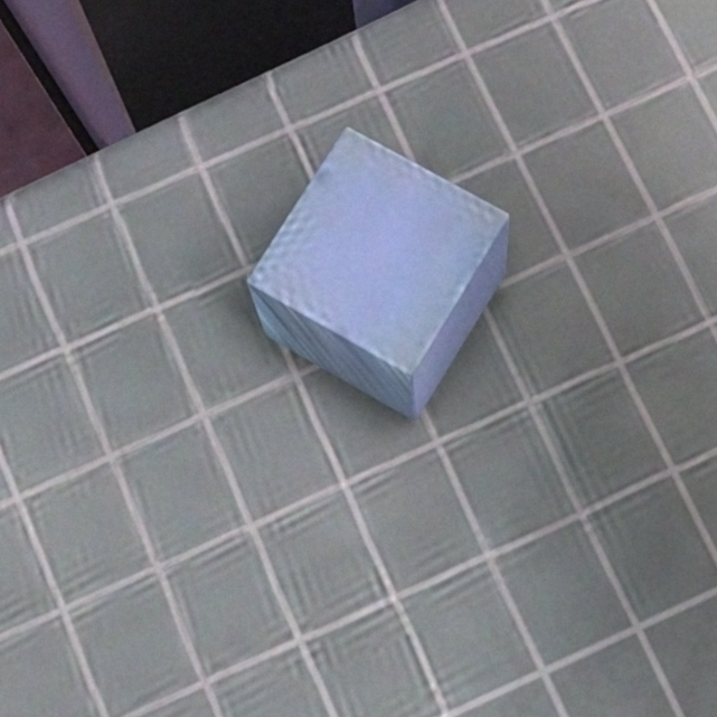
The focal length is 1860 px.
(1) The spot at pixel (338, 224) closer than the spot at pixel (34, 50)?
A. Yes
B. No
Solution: A
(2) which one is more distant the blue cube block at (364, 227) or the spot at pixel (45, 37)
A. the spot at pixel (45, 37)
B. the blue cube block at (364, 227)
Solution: A
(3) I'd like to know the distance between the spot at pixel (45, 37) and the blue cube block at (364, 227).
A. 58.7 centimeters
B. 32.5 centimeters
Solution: A
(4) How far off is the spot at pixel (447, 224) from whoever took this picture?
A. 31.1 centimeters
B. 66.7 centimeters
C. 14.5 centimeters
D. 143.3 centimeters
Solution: B
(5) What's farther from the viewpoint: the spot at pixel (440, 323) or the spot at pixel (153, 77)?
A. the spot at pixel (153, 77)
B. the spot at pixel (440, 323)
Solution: A
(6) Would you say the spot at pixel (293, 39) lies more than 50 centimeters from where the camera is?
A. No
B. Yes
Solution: B
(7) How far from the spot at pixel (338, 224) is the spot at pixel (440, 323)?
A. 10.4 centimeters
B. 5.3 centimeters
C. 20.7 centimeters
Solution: B
